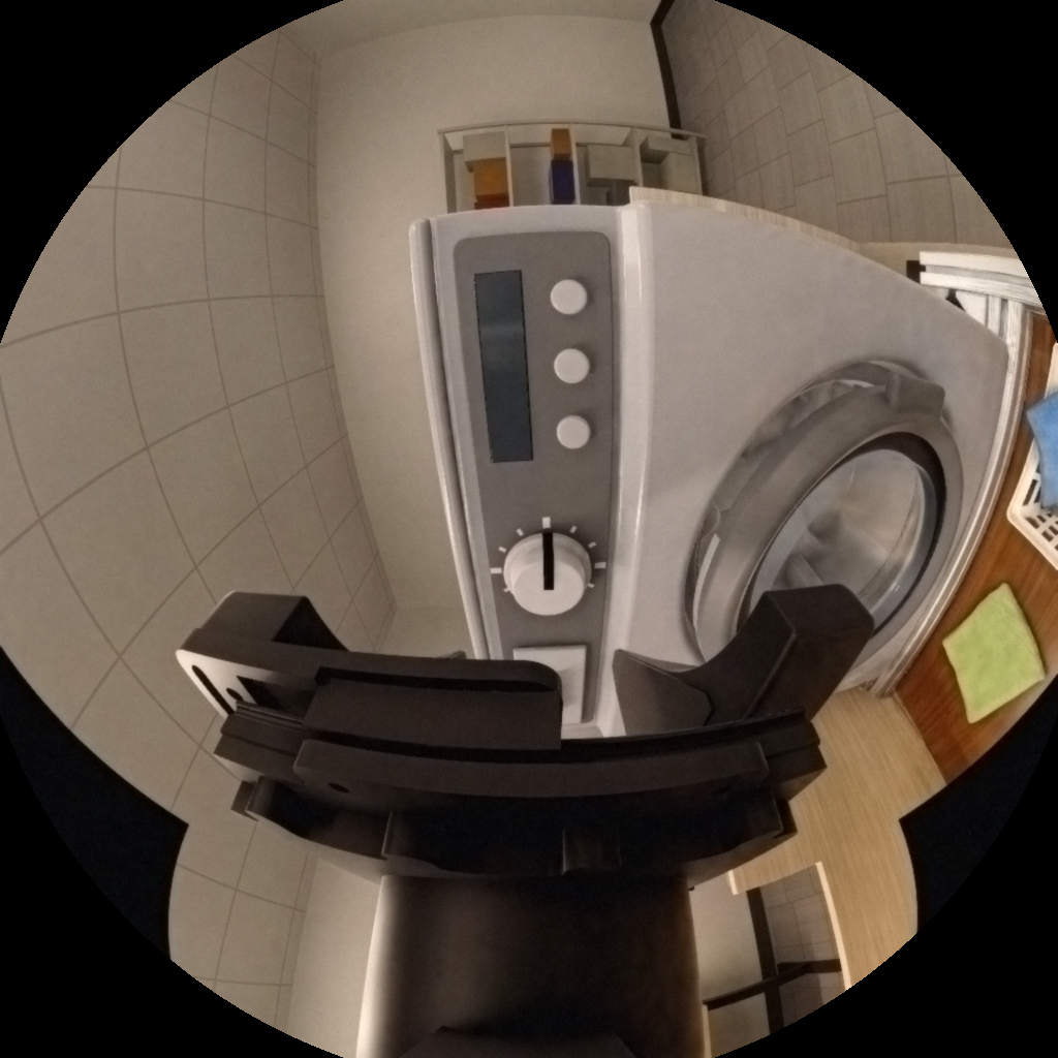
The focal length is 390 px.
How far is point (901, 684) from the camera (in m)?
0.28
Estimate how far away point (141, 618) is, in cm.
97.0
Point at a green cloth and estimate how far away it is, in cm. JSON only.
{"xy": [950, 647], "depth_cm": 21.0}
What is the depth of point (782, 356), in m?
0.14
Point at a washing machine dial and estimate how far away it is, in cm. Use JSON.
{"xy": [538, 574], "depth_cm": 19.8}
